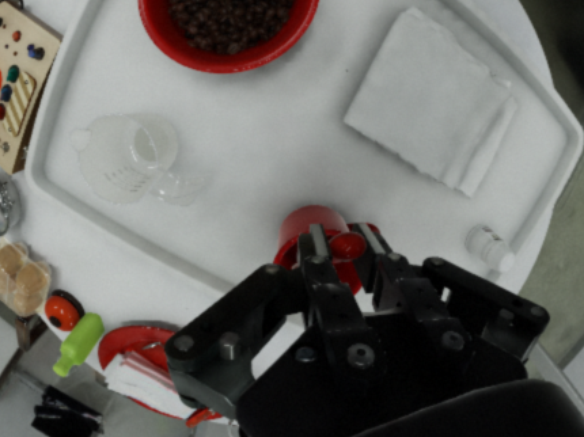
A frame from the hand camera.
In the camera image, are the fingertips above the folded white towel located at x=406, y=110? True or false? False.
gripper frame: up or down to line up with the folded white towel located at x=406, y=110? In the end effector's frame, pointing straight at the folded white towel located at x=406, y=110 requires the gripper to move up.
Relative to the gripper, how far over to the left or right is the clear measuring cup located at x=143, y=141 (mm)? Maybe 179 mm left.
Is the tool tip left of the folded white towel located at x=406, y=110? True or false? true
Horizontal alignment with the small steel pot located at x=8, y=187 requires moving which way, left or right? It's left for the small steel pot located at x=8, y=187.
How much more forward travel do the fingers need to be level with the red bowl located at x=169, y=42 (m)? Close to 0.123 m.
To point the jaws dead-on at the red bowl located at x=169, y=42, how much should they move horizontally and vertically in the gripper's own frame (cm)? The sideways and vertical offset from the gripper's axis to the red bowl located at x=169, y=42 is 12.8 cm left and 12.6 cm up.
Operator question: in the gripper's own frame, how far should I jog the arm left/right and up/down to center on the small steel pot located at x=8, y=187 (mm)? The sideways and vertical offset from the gripper's axis to the small steel pot located at x=8, y=187 is 407 mm left and 24 mm down.
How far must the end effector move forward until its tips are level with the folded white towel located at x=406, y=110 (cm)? It's 14.9 cm.
